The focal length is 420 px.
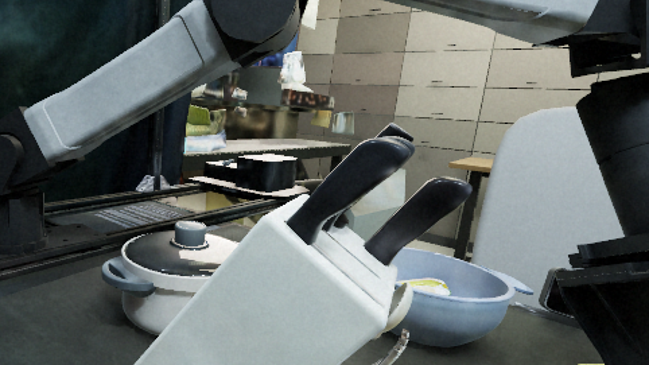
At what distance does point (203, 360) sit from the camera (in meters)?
0.196

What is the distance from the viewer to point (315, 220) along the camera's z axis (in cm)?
18.2

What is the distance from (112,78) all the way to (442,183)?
27.3 centimetres

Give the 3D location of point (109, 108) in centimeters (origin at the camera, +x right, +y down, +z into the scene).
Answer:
(-19.5, -6.6, 33.0)

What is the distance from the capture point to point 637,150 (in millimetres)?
353

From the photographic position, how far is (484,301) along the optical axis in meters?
0.363

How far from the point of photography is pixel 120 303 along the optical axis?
33.5 centimetres

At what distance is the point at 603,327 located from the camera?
0.360 m

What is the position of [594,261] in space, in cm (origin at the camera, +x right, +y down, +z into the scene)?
(16.7, 5.7, 36.7)

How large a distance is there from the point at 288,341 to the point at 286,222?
2.05 inches

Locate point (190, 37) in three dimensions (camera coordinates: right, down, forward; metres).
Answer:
(-0.114, -0.117, 0.321)

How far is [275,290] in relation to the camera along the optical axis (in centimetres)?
18.5

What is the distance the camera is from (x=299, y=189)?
0.898 meters

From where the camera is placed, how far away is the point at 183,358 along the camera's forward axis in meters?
0.198
